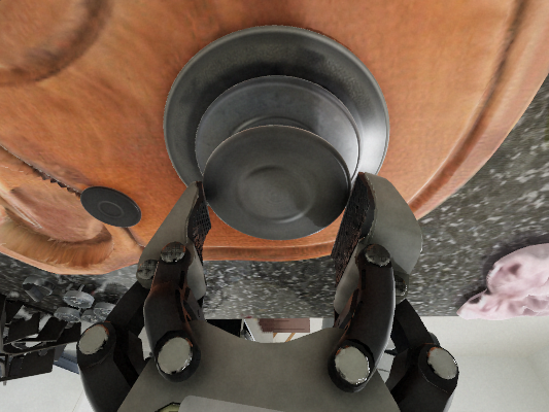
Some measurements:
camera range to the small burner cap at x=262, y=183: 12.6 cm
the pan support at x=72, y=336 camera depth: 50.2 cm
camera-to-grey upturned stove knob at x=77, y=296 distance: 39.6 cm
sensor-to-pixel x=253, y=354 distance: 6.6 cm
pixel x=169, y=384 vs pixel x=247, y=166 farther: pixel x=247, y=166
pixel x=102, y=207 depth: 19.9 cm
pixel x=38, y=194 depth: 22.7 cm
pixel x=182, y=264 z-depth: 8.3 cm
